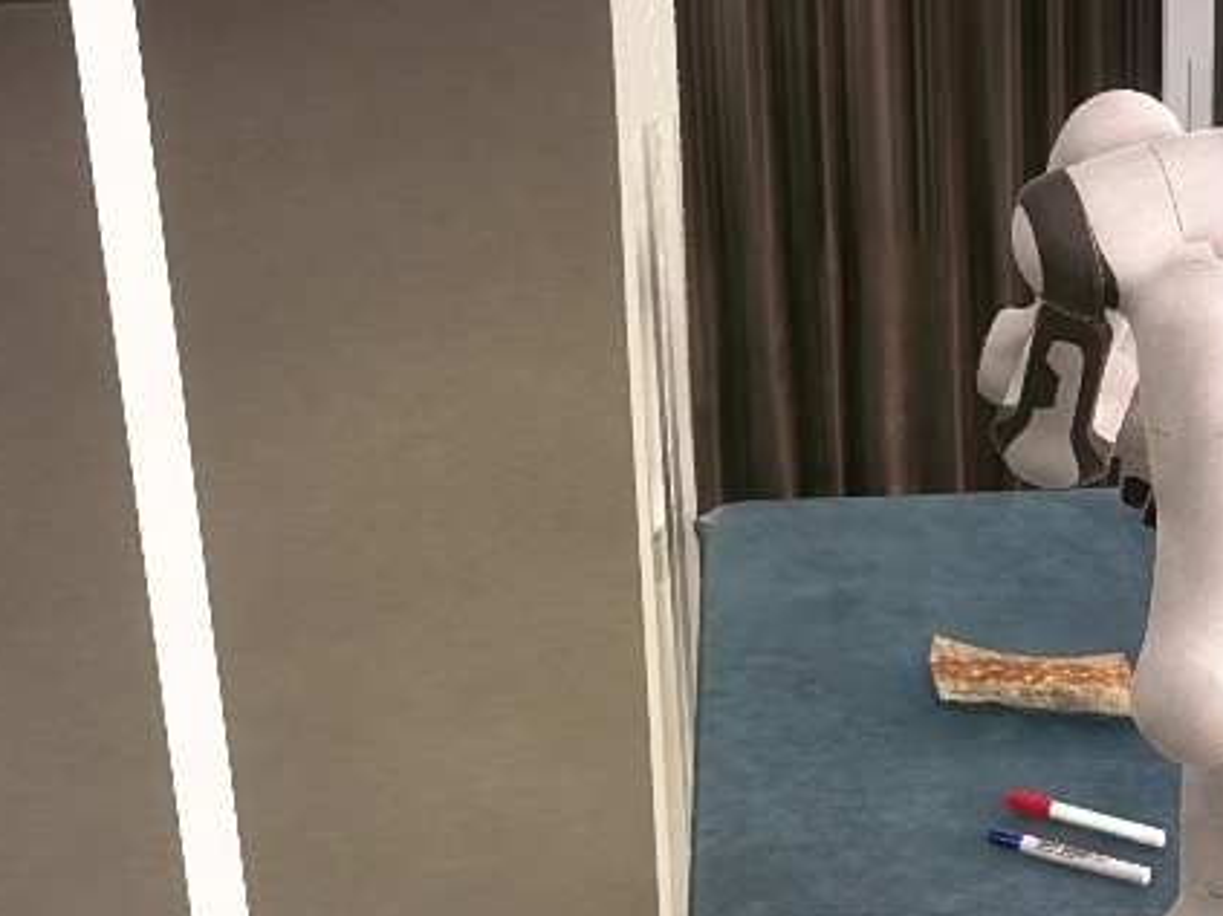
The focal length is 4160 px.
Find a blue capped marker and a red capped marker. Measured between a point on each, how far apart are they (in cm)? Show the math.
Blue capped marker: pixel (1114, 871), depth ≈ 342.3 cm
Red capped marker: pixel (1155, 836), depth ≈ 346.1 cm
Gap across the image ≈ 4.5 cm
Depth gap = 346.1 − 342.3 = 3.8 cm
Distance = √(gap across the image² + depth gap²) = √(4.5² + 3.8²) = 5.9 cm
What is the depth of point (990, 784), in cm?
356.5
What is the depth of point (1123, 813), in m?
3.516
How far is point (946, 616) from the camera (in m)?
3.815
